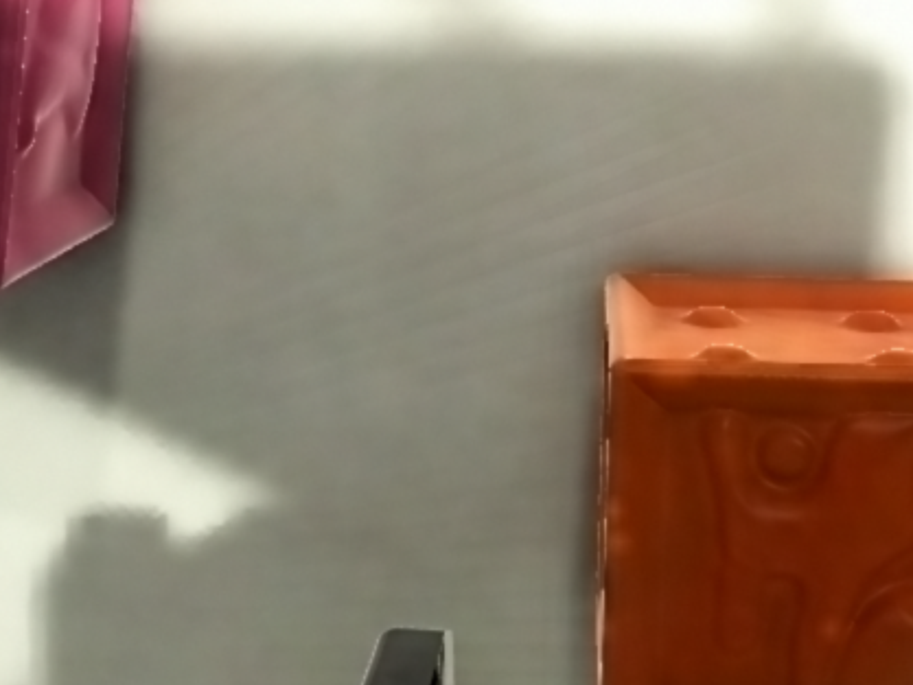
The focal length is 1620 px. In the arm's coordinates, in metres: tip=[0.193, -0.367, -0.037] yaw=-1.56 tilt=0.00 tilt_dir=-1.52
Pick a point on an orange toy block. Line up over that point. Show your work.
Orange toy block: at (747, 473)
Going straight down, the gripper lands at: (826, 560)
Offset right in the image ≈ -0.011 m
Offset up in the image ≈ 0.011 m
Image right, in the arm's axes = (cos(yaw), sin(yaw)) = (cos(-1.56), sin(-1.56)) = (0.011, -1.000)
Image up, in the arm's axes = (-sin(yaw), cos(yaw)) = (1.000, 0.011)
Move = offset right × image right + offset up × image up = -0.011 × (0.011, -1.000) + 0.011 × (1.000, 0.011) = (0.011, 0.011) m
Target = tip + move = (0.193, -0.367) + (0.011, 0.011) = (0.204, -0.356) m
Distance to move = √(0.011² + 0.011²) = 0.016 m
Lined up already (within 0.02 m)? 0.016 < 0.02, so yes
